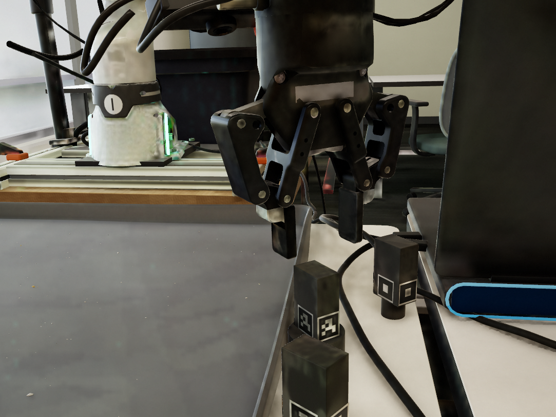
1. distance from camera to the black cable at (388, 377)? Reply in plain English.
Somewhere near 35.1cm.
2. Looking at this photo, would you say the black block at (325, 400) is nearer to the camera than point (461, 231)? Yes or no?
Yes.
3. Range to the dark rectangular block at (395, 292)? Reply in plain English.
Estimated at 43.0cm.
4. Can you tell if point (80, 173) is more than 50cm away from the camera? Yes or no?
Yes.
